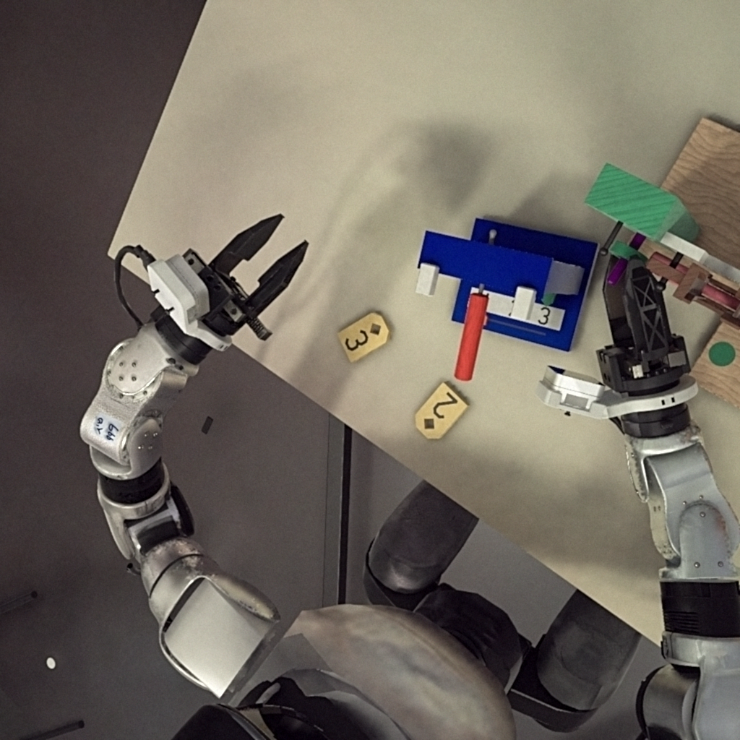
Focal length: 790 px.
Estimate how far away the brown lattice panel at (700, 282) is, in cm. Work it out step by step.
Real size ≈ 2.4 cm
Edge pixels: (689, 304), (706, 271)
Size in pixels = sqrt((706 - 689)^2 + (304 - 271)^2) = 37 px
Depth = focal length * real size / size in pixels = 790 * 2.4 / 37 = 51.2 cm
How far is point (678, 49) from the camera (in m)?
0.709
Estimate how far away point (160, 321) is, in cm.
67.4
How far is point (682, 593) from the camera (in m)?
0.602
